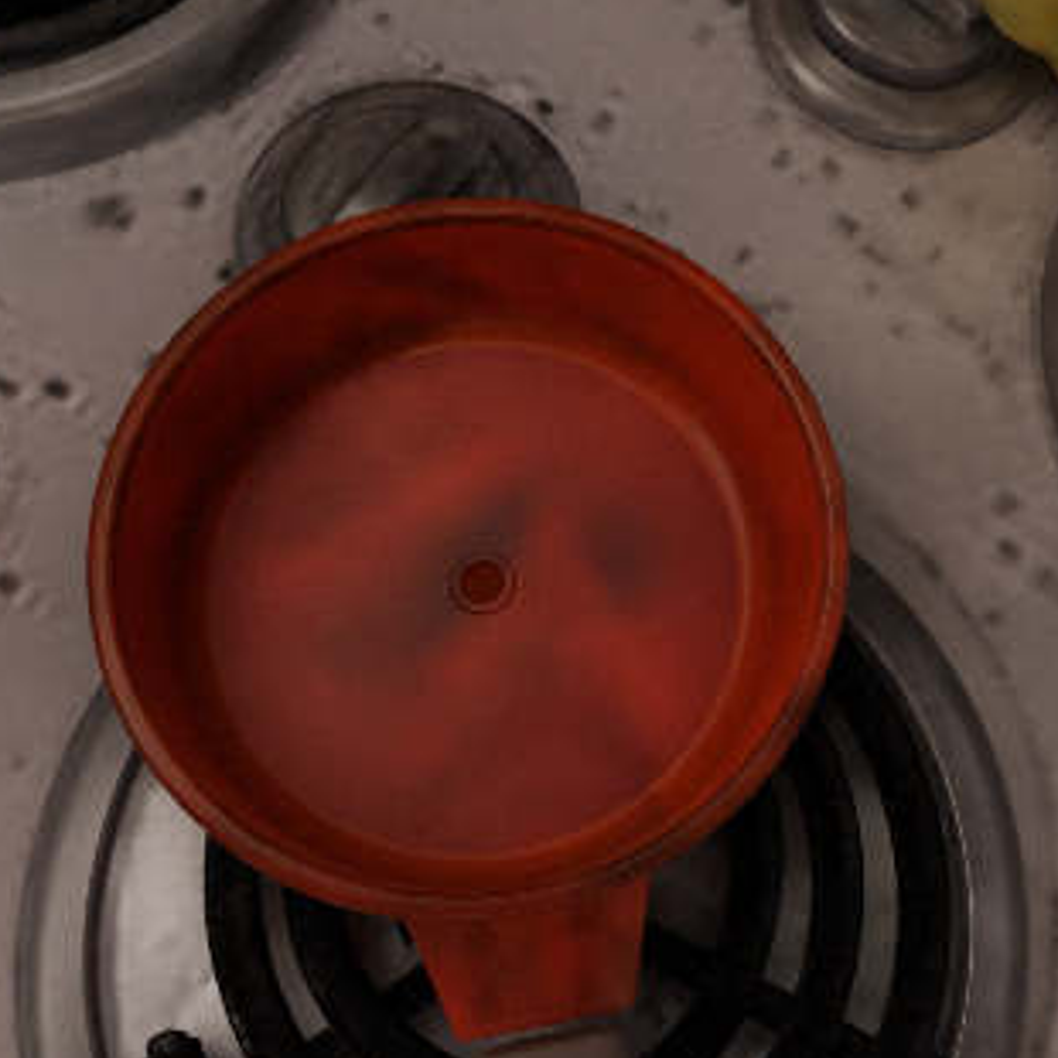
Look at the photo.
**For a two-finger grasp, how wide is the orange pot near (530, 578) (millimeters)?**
90 mm

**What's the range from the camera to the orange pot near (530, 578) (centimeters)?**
22.9 cm

